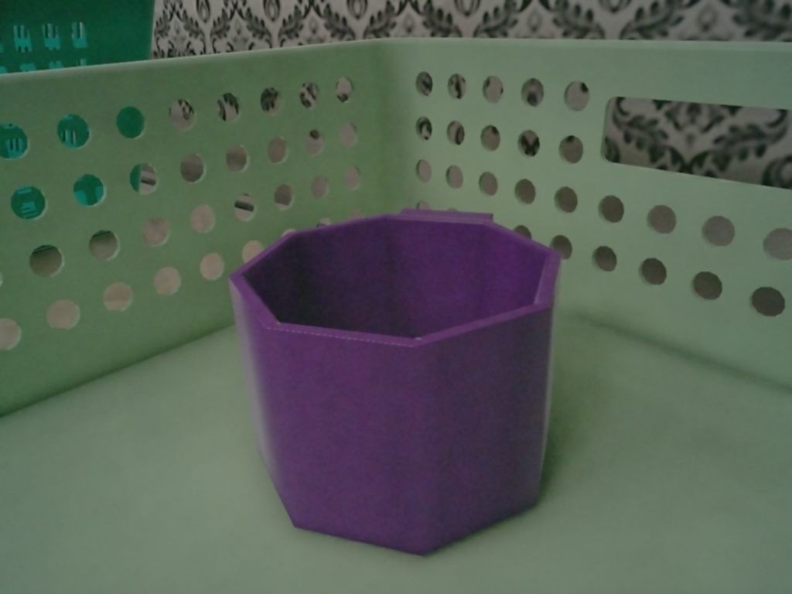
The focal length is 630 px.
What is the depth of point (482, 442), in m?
0.111
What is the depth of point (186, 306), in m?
0.189
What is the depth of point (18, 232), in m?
0.154
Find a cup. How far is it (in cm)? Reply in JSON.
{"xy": [439, 353], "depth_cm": 9.9}
